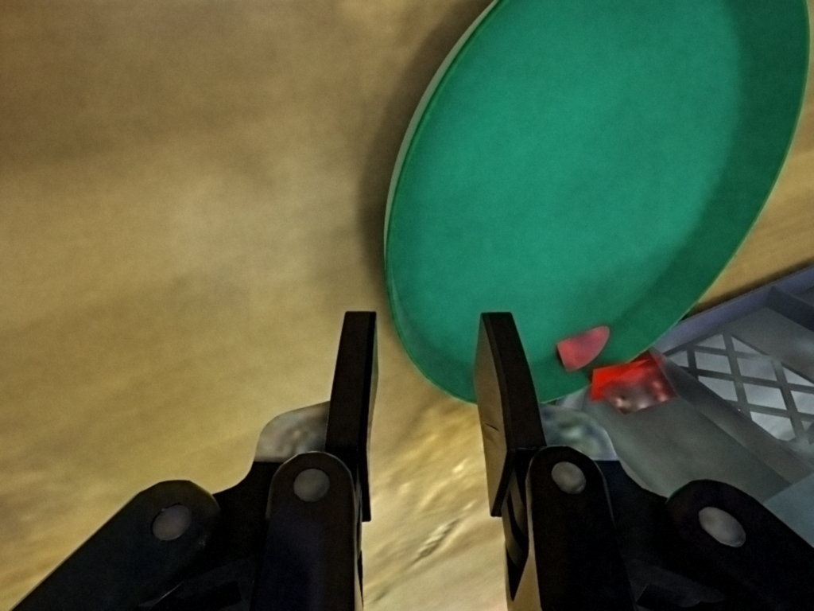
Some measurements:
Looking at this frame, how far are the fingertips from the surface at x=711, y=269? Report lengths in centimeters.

Approximately 18.8 centimeters.

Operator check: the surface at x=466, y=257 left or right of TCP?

Right, judging by the image.

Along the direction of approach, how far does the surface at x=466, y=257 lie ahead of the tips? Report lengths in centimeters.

The surface at x=466, y=257 is 7.3 centimeters ahead.

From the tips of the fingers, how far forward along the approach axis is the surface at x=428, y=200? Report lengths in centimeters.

6.7 centimeters more.

